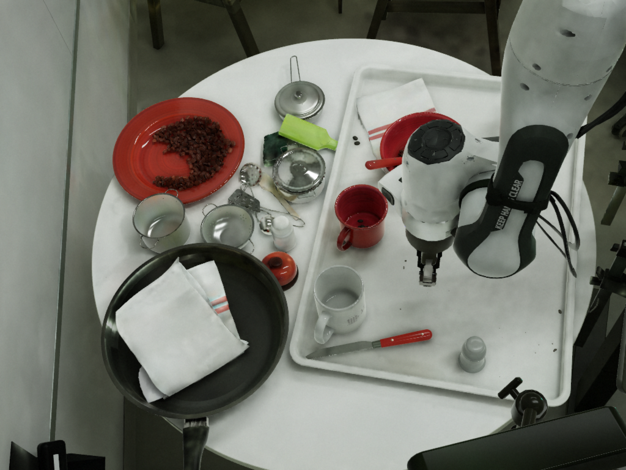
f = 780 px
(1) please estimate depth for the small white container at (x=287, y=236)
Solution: 1.4 m
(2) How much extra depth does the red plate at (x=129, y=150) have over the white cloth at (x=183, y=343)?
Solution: 0.3 m
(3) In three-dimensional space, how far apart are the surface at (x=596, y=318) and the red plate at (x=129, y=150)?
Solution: 0.9 m
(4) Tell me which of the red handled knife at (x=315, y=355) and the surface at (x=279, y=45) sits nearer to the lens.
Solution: The red handled knife at (x=315, y=355)
